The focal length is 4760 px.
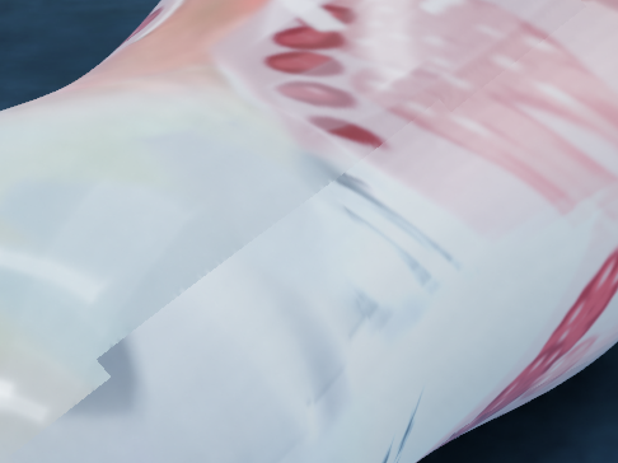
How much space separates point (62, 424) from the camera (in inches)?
17.65

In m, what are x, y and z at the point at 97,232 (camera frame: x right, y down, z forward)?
(-0.021, 0.000, 0.468)

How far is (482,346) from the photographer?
0.53m

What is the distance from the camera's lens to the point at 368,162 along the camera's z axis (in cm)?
51.3

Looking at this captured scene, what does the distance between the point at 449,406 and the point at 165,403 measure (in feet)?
0.25

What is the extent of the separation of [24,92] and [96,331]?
23.4 centimetres

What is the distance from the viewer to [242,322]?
474 mm

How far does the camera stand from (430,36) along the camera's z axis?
53.5 centimetres

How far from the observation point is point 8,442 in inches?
17.52

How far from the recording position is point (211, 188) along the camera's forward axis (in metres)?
0.49

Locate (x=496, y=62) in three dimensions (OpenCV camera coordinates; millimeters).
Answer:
(21, -19, 538)

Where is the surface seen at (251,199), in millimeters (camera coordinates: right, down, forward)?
(-6, -3, 490)

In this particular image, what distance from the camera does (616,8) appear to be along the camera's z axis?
1.822 feet

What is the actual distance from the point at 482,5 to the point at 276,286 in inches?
2.82

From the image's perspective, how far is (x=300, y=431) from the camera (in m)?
0.48
